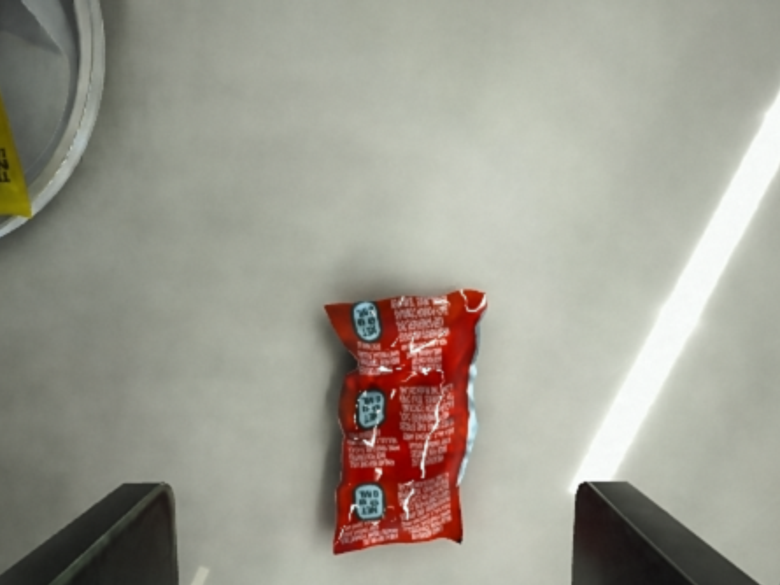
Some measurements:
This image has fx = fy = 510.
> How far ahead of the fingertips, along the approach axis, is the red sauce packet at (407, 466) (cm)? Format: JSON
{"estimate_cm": 4.9}
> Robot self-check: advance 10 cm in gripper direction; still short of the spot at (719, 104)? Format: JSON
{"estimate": false}
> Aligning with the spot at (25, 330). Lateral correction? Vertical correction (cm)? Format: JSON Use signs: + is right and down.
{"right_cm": -9.0, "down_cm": -2.5}
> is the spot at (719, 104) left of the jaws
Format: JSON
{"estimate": false}
